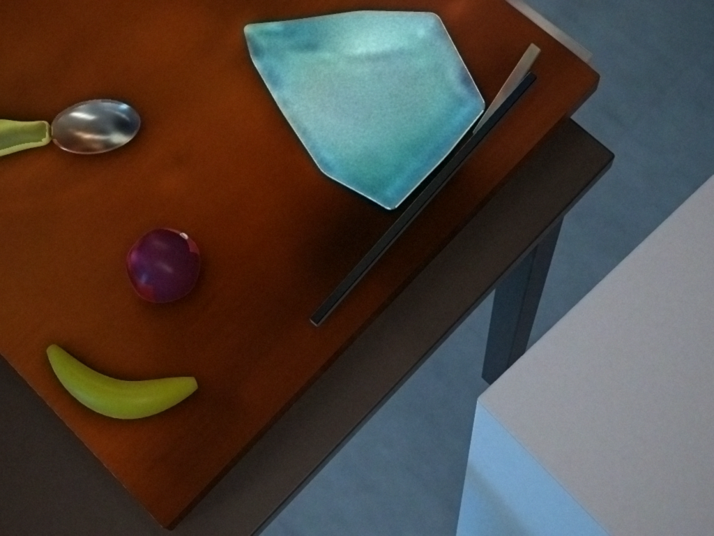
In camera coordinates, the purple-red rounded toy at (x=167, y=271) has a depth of 29.8 in.
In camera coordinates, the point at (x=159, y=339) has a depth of 30.7 in.
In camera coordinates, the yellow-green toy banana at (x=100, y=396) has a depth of 29.6 in.
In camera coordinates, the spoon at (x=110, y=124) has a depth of 32.3 in.
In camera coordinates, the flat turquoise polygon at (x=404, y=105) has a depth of 32.0 in.
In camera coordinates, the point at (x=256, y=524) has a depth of 30.1 in.
